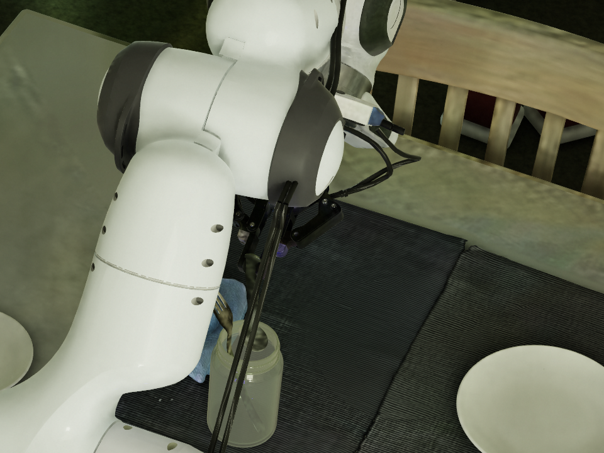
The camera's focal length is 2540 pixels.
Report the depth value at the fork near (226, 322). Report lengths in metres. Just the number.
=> 2.66
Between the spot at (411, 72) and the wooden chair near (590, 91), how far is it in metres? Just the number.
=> 0.23
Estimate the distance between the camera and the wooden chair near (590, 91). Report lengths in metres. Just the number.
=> 3.09
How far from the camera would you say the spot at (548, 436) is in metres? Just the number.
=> 2.76
